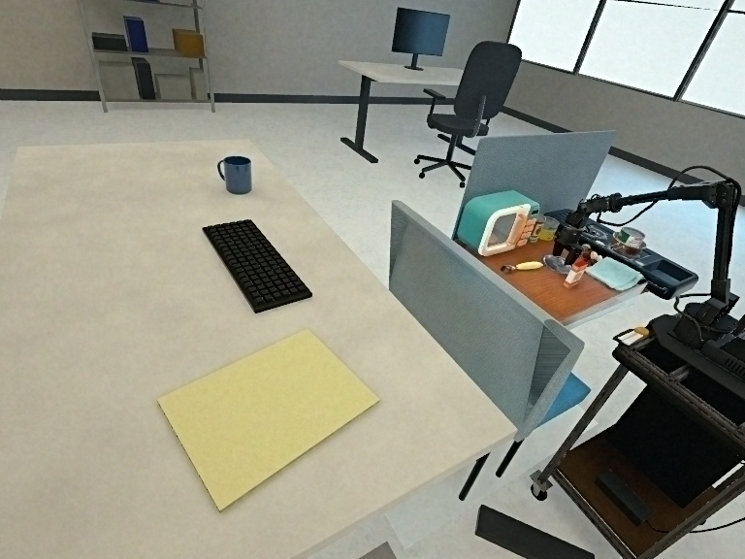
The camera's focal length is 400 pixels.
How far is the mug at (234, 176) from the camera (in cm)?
128.6
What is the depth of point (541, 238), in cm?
132.6
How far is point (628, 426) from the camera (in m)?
1.262
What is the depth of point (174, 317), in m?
0.767
